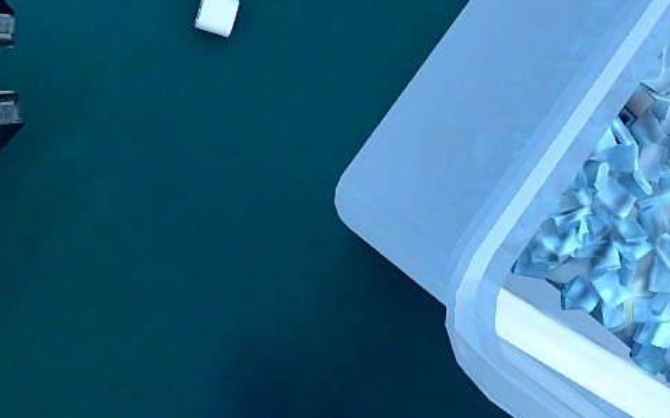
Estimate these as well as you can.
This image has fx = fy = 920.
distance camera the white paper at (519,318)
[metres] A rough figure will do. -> 0.22 m
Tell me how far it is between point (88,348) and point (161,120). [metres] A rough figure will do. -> 0.07 m
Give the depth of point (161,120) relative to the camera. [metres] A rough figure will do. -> 0.26 m
